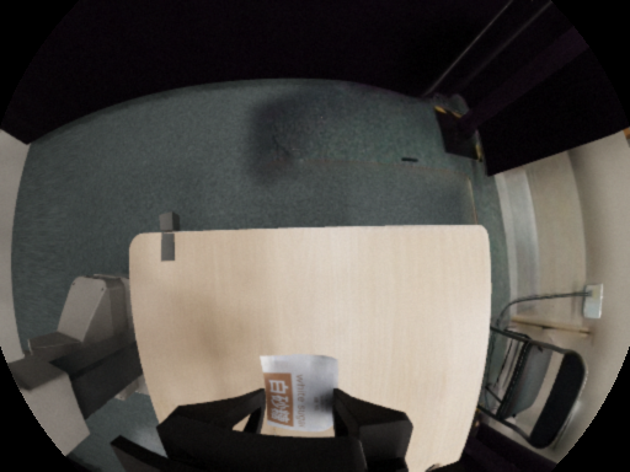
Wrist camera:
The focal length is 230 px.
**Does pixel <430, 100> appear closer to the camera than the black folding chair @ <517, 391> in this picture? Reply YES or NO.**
NO

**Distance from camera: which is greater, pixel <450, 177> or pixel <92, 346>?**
Pixel <450, 177>

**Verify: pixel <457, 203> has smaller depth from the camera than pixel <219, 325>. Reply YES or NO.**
NO

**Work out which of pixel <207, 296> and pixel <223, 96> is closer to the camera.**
Pixel <207, 296>

